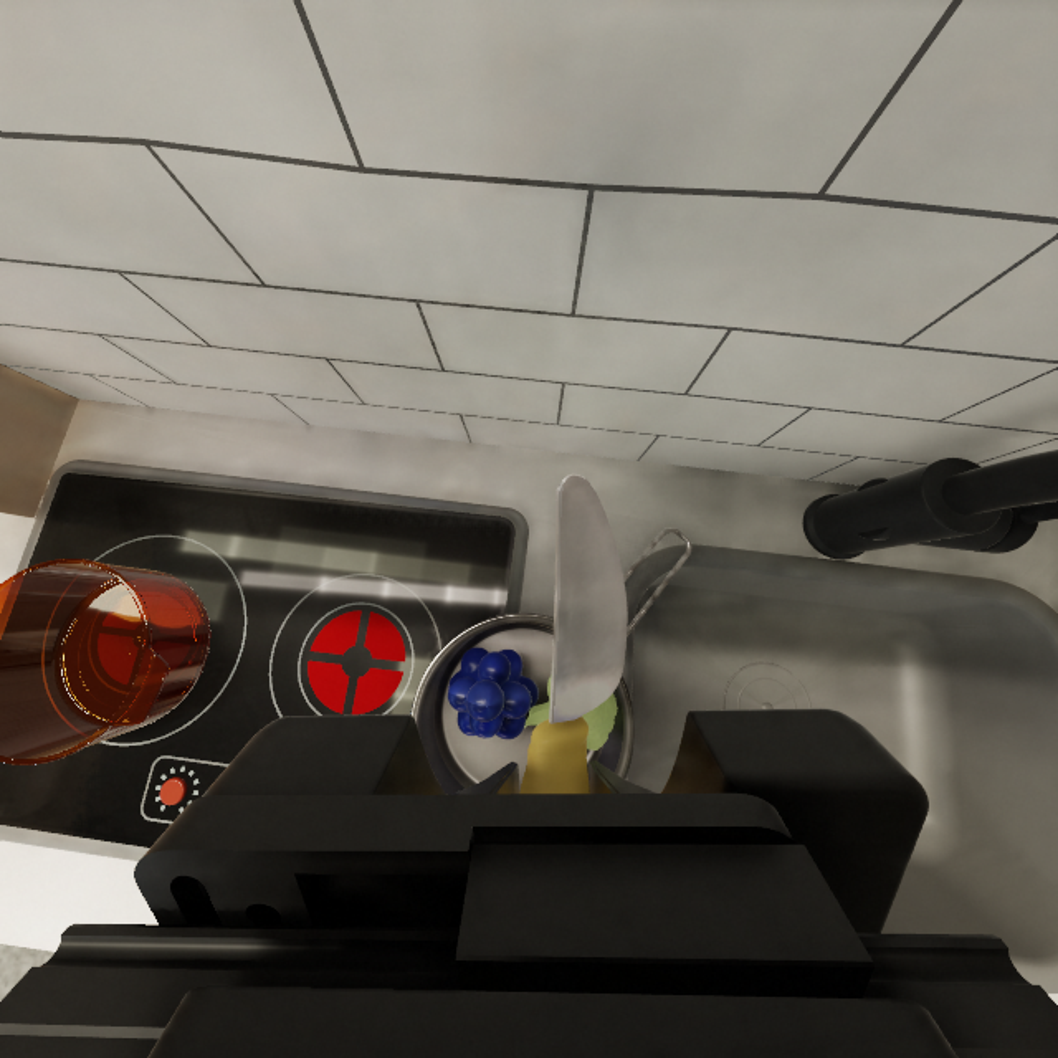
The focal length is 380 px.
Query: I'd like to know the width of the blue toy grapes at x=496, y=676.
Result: ~4.4 cm
